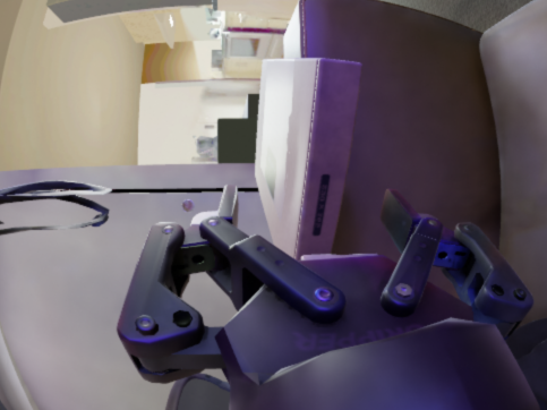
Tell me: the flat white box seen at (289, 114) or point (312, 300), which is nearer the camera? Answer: Looks like point (312, 300).
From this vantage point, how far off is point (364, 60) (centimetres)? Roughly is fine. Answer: Point (364, 60) sits about 26 centimeters away.
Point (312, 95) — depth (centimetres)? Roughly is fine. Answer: About 14 centimeters from the camera.
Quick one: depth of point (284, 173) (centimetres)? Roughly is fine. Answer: Around 22 centimeters.
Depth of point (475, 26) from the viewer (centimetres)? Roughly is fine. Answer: 63 centimeters, roughly.
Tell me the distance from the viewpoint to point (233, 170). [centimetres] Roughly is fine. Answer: Maybe 142 centimeters.
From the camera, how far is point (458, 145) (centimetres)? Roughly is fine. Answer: 28 centimeters from the camera.
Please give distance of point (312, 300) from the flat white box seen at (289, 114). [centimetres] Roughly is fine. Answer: About 15 centimeters.
